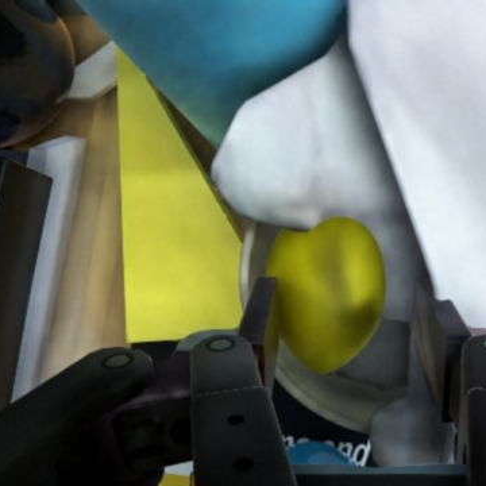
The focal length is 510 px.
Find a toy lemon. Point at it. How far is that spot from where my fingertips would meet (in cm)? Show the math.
Where the fingertips would meet: pixel (346, 308), depth: about 14.8 cm
Toy lemon: pixel (339, 294), depth: about 13.8 cm
Ahead = object depth - fingertip depth = 13.8 - 14.8 = -1.0 cm
Right of the fingertips: about -0.2 cm
Down from the fingertips: about -0.5 cm
Total distance = sqrt(ahead^2 + right^2 + down^2) = sqrt((-1.0)^2 + (-0.2)^2 + (-0.5)^2) = 1.1 cm
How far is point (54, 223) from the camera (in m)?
0.263
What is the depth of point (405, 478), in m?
0.071
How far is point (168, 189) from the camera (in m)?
0.237
